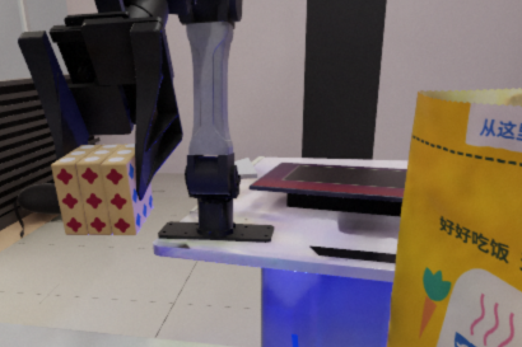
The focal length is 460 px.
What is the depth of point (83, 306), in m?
2.10
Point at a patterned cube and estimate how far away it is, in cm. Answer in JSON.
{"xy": [91, 177], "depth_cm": 33.5}
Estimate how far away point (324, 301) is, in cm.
87.7
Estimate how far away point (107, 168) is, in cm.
32.9
